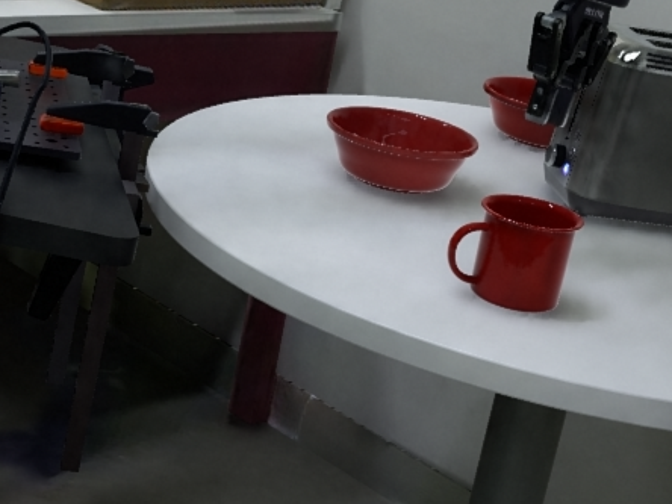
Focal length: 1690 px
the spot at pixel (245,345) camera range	2.92 m.
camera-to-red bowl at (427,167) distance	1.75 m.
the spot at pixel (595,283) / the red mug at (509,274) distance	0.16 m.
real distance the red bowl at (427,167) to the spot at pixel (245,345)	1.22 m.
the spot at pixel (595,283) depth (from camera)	1.61 m.
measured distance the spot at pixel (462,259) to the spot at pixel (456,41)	1.03 m.
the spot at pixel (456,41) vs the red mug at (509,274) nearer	The red mug at (509,274).
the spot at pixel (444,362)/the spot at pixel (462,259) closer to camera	The spot at pixel (444,362).
